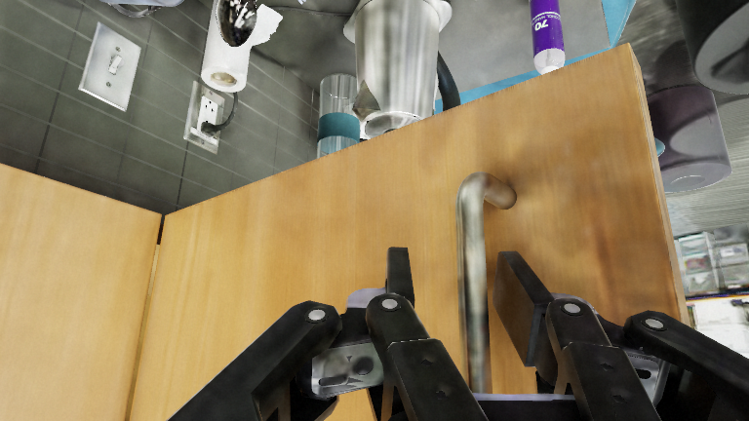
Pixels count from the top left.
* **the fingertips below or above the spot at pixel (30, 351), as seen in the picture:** Above.
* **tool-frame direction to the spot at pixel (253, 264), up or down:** Down.
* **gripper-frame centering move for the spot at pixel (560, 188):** 1.7 inches right, then 1.0 inches up.
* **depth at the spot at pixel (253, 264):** 11.3 inches.
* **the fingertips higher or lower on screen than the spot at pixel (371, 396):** Higher.
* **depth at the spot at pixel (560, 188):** 6.9 inches.
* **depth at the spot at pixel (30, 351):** 11.4 inches.
